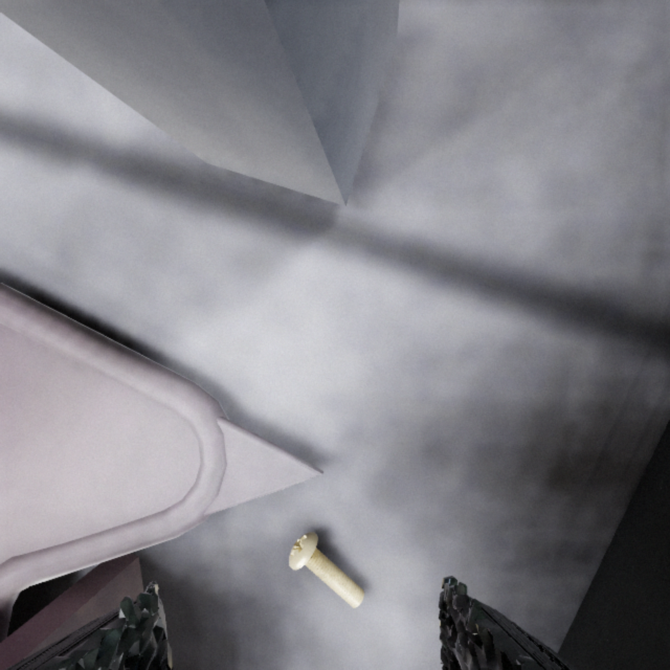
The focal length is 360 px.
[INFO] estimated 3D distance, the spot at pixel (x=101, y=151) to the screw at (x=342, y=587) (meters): 0.16
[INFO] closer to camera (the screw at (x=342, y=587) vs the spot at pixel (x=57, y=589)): screw at (x=342, y=587)
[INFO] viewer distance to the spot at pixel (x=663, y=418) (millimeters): 105
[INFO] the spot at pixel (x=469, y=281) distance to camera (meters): 0.11
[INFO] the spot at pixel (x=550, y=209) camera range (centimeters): 10
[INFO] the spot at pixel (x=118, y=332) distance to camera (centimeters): 12
